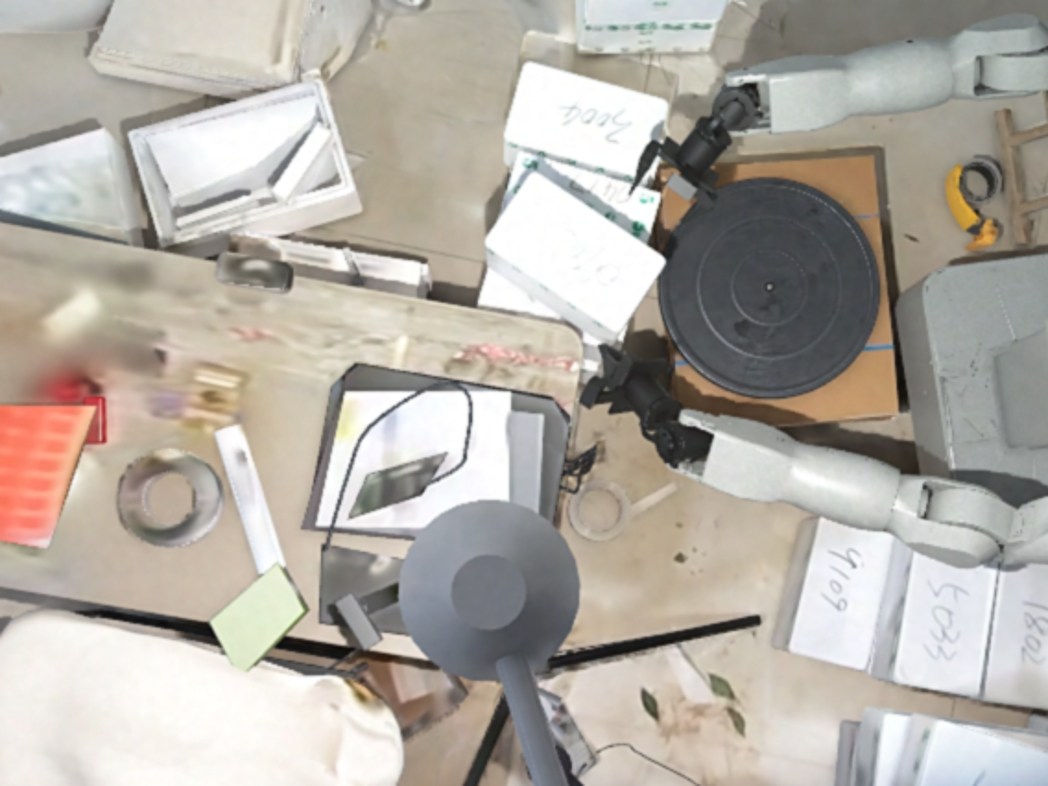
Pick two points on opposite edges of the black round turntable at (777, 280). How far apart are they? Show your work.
True span ~ 40.0 cm
Opposite edges: (691, 367), (846, 212)
Span in the image = sqrt((846 - 691)**2 + (367 - 212)**2) = 219 px
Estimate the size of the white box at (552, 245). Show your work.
True span ~ 25.8 cm
Opposite edges: (502, 212), (640, 304)
Span in the image = sqrt((640 - 502)**2 + (304 - 212)**2) = 166 px
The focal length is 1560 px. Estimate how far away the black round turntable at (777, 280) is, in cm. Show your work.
Depth = focal length * true span / span in the image = 1560 * 40.0 / 219 = 284.9 cm
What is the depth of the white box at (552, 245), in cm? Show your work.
Depth = focal length * true span / span in the image = 1560 * 25.8 / 166 = 242.5 cm
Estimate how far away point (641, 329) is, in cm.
295.7
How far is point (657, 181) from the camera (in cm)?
284.5
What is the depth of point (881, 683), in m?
2.929
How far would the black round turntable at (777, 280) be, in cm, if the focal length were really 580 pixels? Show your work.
Depth = focal length * true span / span in the image = 580 * 40.0 / 219 = 105.9 cm
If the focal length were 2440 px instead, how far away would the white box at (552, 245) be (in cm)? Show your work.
Depth = focal length * true span / span in the image = 2440 * 25.8 / 166 = 379.2 cm
